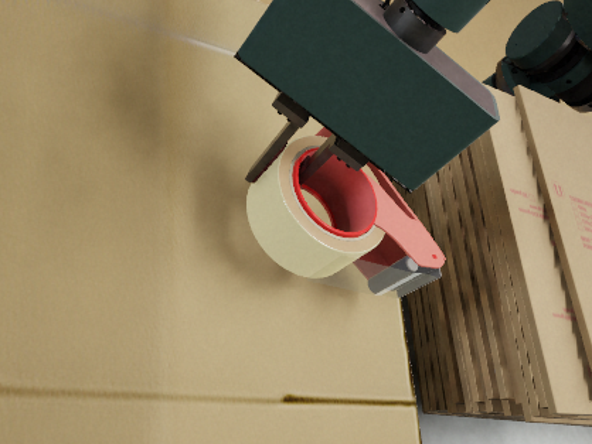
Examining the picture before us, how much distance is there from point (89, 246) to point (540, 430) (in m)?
0.655

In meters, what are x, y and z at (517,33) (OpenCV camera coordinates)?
(0.356, -0.305, 0.927)

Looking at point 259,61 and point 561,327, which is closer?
point 259,61

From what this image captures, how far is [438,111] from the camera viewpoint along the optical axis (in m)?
0.355

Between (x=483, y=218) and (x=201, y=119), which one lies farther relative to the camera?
(x=483, y=218)

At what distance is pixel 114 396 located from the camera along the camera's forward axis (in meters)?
0.377

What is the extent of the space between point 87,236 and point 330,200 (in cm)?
19.3

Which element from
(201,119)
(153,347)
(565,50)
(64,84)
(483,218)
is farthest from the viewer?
(565,50)

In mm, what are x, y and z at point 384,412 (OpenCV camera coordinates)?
(72, 155, 490)

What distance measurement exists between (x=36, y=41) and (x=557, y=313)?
539 millimetres

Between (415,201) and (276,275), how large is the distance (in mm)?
342

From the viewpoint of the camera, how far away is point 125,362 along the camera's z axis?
15.30 inches

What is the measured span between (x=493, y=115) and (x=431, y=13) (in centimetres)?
7.6

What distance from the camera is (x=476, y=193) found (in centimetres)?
66.5

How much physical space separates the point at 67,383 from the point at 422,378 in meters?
0.448

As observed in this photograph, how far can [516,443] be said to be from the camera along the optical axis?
29.88 inches

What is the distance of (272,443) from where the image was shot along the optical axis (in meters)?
0.426

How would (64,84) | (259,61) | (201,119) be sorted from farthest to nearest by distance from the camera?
(201,119) > (64,84) > (259,61)

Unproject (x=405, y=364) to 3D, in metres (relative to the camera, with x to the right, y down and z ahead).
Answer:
(0.096, 0.123, 0.521)

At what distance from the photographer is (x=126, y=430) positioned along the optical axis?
374 mm

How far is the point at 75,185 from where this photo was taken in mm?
414

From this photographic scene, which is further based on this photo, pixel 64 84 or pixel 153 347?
pixel 64 84

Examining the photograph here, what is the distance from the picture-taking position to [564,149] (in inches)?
27.79
